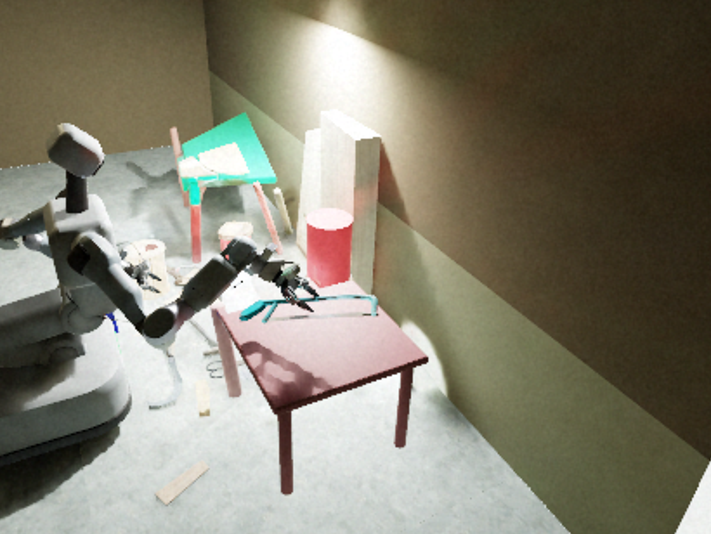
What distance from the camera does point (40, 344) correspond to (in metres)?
2.00

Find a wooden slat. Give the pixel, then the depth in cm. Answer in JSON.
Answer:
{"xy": [169, 494], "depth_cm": 191.6}

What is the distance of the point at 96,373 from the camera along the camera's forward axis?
6.599 ft

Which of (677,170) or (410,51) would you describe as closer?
(677,170)

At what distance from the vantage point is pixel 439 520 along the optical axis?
6.218 ft

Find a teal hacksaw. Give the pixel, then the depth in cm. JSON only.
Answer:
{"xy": [248, 311], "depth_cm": 194.3}

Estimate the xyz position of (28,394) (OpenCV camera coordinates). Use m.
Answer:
(-1.094, 0.426, 1.906)

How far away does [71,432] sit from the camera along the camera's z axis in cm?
198.3

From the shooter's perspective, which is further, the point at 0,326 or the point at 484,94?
the point at 0,326

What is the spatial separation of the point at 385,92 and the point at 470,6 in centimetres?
59.8

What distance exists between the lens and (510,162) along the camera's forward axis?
1748 mm

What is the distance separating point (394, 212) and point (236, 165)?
1043 millimetres

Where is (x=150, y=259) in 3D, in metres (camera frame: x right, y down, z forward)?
(-1.002, -0.039, 2.779)

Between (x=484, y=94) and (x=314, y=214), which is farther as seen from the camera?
(x=314, y=214)

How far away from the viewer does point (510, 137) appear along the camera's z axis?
67.93 inches

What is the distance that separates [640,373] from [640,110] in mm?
651

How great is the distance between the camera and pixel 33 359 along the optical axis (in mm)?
2007

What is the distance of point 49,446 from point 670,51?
214.9 centimetres

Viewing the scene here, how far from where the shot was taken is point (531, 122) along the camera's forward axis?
1.64m
